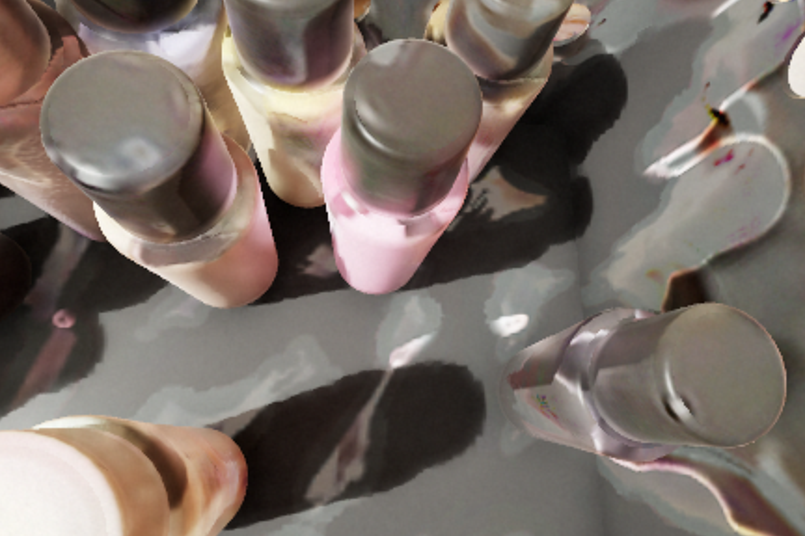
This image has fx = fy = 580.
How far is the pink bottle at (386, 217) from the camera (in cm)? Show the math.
Real size: about 2.3 cm
Edges: (326, 203), (443, 231)
Size in the image = sqrt((443 - 326)^2 + (231 - 203)^2) = 120 px
Depth = focal length * real size / size in the image = 580 * 2.3 / 120 = 11.1 cm
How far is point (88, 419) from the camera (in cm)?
8.3
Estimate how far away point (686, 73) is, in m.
0.146
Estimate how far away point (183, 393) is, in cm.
15.3
